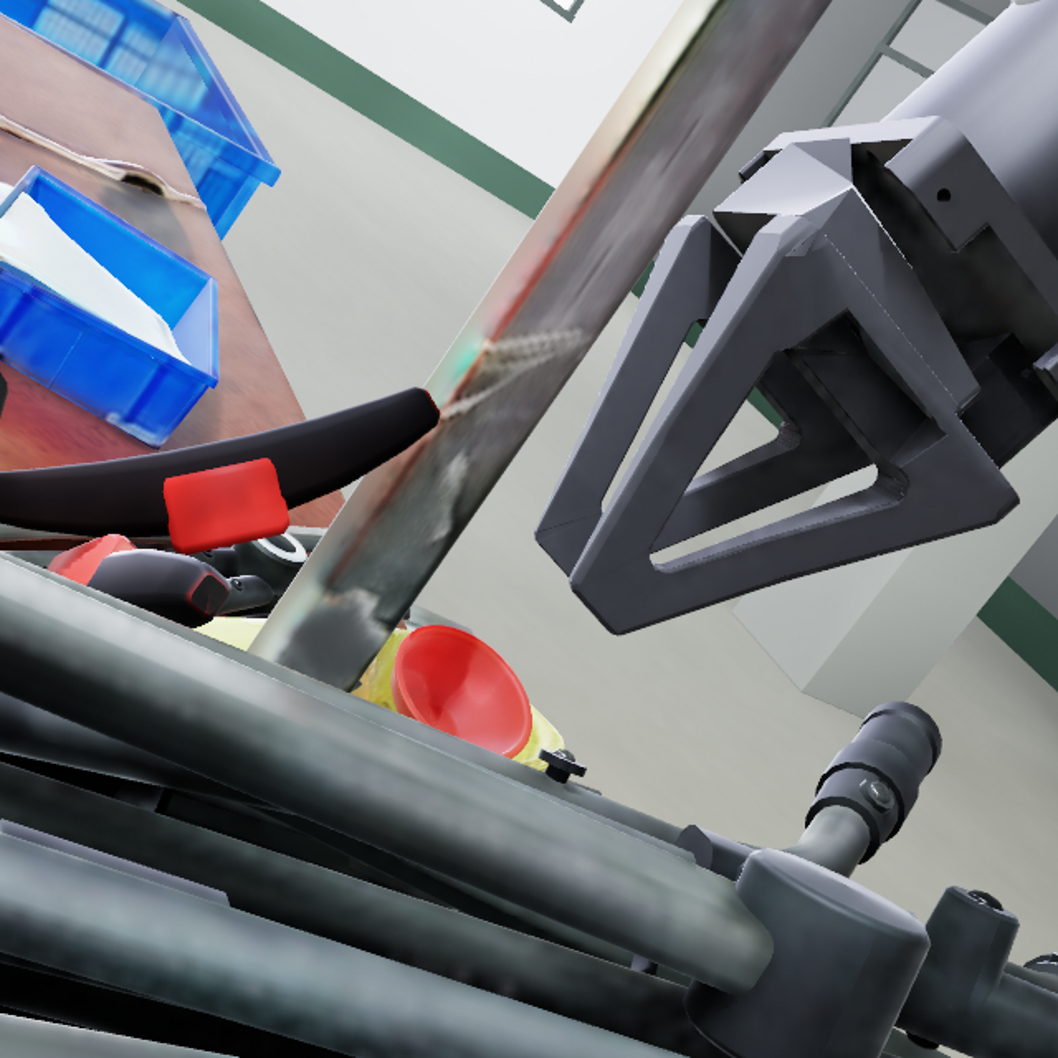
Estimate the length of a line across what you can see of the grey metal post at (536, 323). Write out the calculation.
True span: about 4.3 cm
Endpoints: (487, 289), (584, 356)
Apparent span = sqrt((584 - 487)^2 + (356 - 289)^2) = 118 px
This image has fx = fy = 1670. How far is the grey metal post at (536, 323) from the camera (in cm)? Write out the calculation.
Depth = focal length * true span / apparent span = 1670 * 4.3 / 118 = 60.9 cm
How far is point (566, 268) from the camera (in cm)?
59.2
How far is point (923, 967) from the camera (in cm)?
36.9
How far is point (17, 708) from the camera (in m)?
0.36
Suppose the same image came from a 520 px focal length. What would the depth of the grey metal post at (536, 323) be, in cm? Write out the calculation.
Depth = focal length * true span / apparent span = 520 * 4.3 / 118 = 18.9 cm
